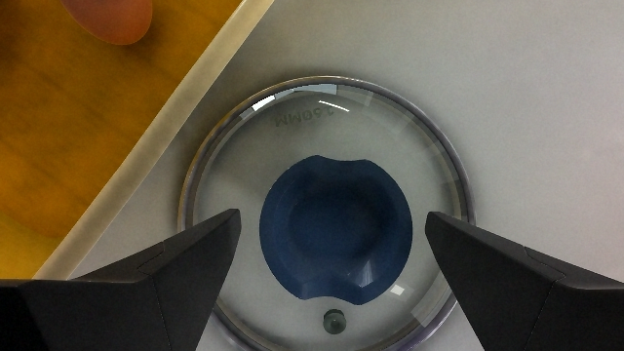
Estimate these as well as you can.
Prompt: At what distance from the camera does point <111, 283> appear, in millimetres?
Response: Looks like 46mm.

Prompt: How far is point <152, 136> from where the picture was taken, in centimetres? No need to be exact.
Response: 9cm from the camera.

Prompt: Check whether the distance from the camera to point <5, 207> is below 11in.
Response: yes

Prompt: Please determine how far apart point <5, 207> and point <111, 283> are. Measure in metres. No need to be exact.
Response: I get 0.17m.

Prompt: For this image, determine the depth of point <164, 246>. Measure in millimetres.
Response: The camera is 70mm from point <164, 246>.

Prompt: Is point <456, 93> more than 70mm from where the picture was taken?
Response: yes

